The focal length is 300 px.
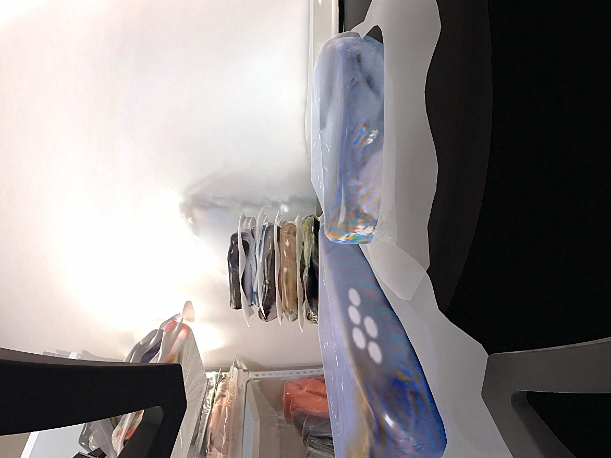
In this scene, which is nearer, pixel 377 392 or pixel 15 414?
pixel 15 414

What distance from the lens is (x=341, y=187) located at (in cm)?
19.5

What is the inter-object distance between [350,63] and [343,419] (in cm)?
23.7

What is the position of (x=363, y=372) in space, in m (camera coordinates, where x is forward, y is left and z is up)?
(0.122, -0.025, -0.063)

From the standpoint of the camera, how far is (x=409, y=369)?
0.116 m

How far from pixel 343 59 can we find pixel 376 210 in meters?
0.106

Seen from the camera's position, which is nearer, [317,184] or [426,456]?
[426,456]

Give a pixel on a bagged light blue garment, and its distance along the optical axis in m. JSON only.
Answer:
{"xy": [258, 236], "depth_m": 0.521}

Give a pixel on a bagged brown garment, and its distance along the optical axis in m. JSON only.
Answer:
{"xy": [294, 232], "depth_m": 0.519}

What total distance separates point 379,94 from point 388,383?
6.85 inches

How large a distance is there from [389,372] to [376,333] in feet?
0.087

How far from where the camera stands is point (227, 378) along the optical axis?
0.935 meters

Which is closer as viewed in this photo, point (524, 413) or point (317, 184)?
point (524, 413)

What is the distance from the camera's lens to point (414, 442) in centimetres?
9.3

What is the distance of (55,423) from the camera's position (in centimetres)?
2.6

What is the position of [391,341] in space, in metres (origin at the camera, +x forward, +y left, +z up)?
(0.134, -0.041, -0.053)

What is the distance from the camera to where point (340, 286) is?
0.188 meters

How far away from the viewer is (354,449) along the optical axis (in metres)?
0.135

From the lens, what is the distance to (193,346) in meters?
0.434
